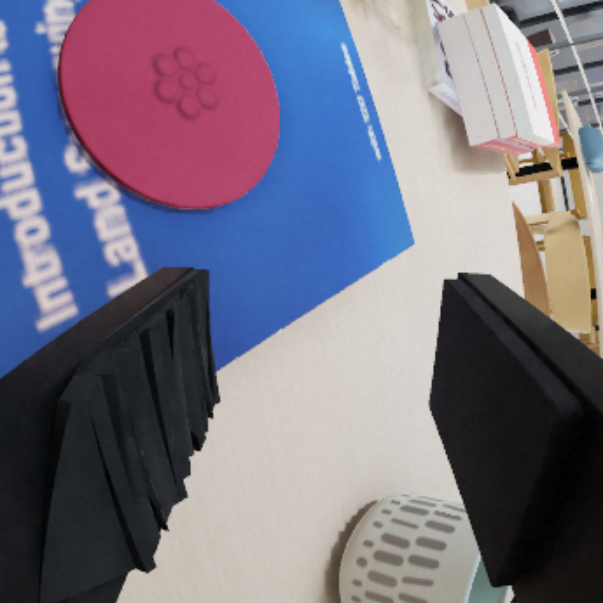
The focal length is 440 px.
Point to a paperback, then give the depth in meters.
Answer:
(483, 55), 0.367 meters

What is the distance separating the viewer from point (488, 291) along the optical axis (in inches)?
2.54

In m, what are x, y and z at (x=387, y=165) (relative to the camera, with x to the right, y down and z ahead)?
(0.046, -0.076, 0.229)

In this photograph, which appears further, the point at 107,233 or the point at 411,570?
the point at 411,570

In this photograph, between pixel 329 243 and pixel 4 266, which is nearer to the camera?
pixel 4 266

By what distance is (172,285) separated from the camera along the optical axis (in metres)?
0.067

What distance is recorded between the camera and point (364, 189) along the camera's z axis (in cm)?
21.0

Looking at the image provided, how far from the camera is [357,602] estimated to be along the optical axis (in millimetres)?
211

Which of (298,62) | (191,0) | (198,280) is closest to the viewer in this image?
(198,280)

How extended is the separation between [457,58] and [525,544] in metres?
0.469

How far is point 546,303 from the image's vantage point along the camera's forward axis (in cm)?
72.9

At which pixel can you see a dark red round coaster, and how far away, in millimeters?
[170, 112], 126 millimeters

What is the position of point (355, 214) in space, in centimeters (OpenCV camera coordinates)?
(2.5, -4.1, 20.2)

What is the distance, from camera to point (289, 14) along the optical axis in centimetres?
17.8

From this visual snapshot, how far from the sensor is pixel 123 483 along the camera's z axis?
0.041 metres

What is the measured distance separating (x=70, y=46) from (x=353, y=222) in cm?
14.2

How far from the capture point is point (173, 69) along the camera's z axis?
127mm

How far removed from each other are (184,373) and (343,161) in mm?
158

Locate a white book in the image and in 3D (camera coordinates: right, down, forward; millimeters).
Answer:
[432, 63], at (128, -244, 383)

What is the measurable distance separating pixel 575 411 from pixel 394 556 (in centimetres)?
22.3
